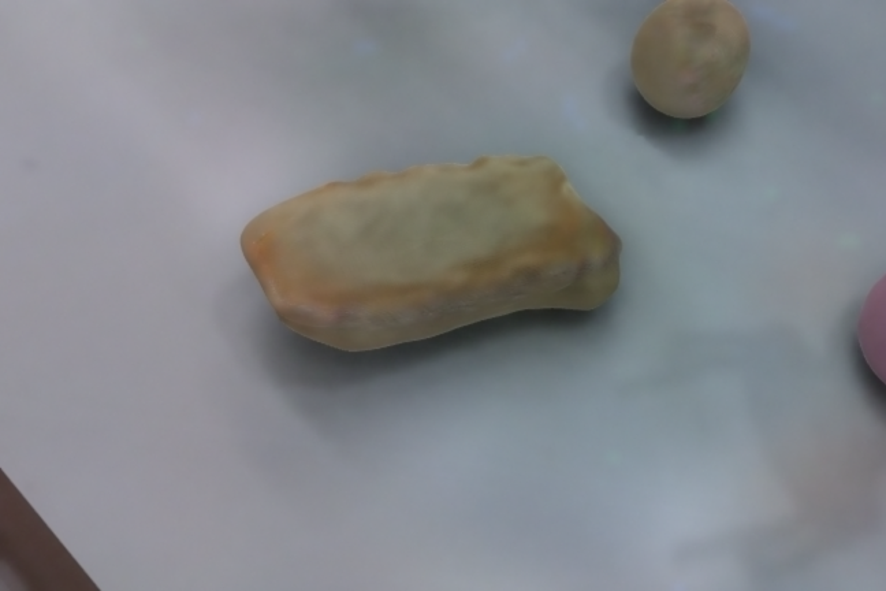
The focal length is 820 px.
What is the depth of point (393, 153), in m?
0.382
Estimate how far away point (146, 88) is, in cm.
38.0
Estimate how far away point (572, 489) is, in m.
0.317
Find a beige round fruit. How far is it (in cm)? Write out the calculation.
Pixel: (703, 55)
Edges: (630, 58), (748, 58)
Apparent size = 748 - 630 = 118 px
Real size ≈ 5.7 cm
Depth = focal length · real size / apparent size = 820 · 5.7 / 118 = 39.6 cm
